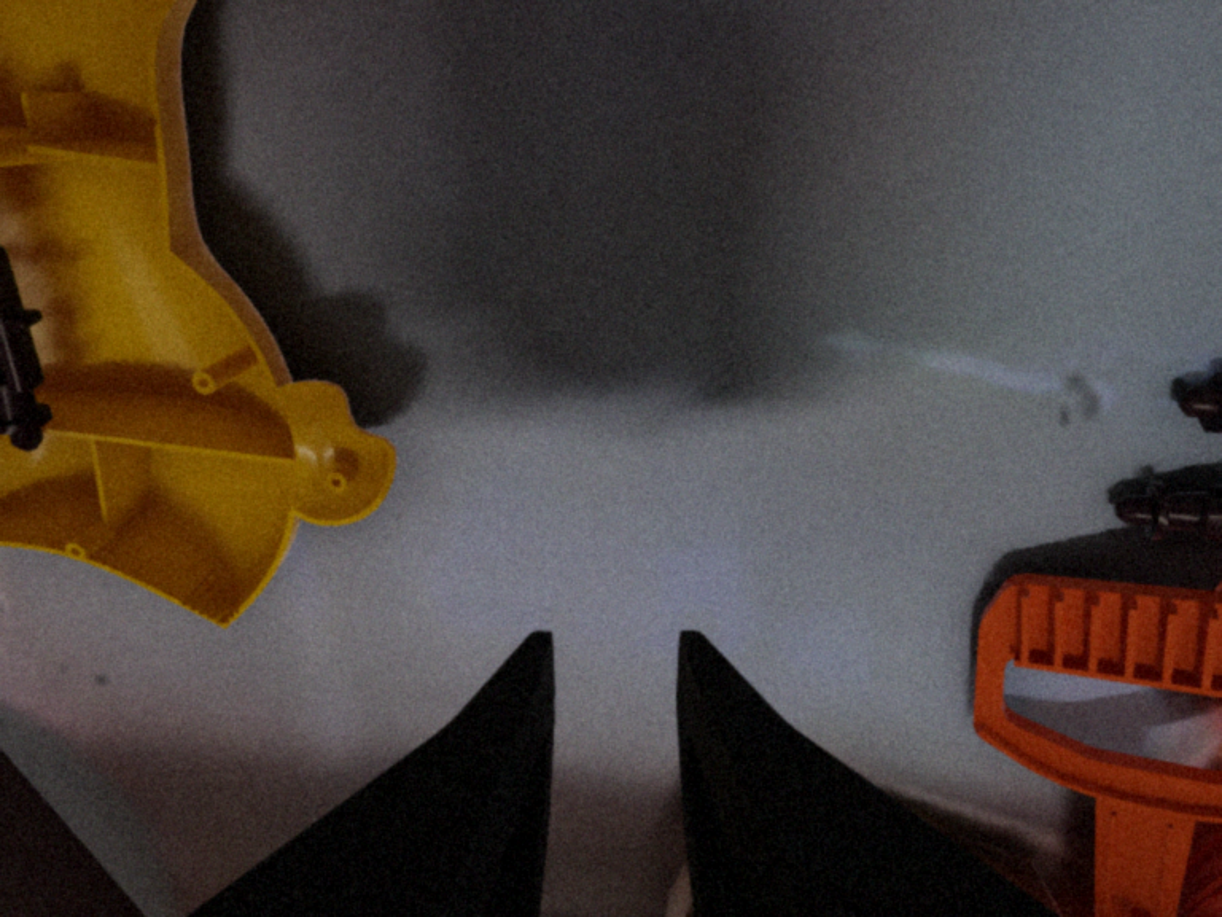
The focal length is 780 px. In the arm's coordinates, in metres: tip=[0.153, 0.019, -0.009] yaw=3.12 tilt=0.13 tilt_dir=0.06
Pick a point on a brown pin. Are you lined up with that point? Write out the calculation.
Brown pin: pixel (1159, 510)
Spot straight below the gripper: (651, 475)
Gap right in the picture ≈ 0.098 m
Gap up in the picture ≈ 0.004 m
Picture right, in the arm's axes = (cos(yaw), sin(yaw)) = (cos(3.12), sin(3.12)) = (-1.000, 0.022)
Picture up, in the arm's axes = (-sin(yaw), cos(yaw)) = (-0.022, -1.000)
Move = gap right × picture right + gap up × picture up = 0.098 × (-1.000, 0.022) + 0.004 × (-0.022, -1.000) = (-0.098, -0.002) m
Target = tip + move = (0.153, 0.019) + (-0.098, -0.002) = (0.055, 0.017) m
Length of the move = √((-0.098)² + (-0.002)²) = 0.098 m
Lined up (within 0.02 m)? 0.098 ≥ 0.02, so no
